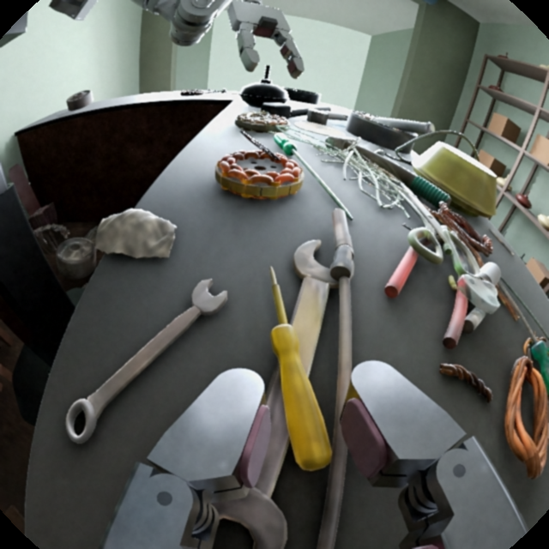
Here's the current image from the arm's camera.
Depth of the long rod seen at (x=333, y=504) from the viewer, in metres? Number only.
0.080
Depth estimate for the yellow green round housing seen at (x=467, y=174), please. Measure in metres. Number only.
0.330
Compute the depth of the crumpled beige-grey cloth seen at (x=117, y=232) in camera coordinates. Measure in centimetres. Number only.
18.6
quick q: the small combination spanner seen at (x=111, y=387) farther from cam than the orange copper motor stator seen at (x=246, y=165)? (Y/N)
N.
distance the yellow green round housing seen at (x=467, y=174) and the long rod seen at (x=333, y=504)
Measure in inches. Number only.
19.7
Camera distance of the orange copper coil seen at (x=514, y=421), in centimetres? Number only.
10.4
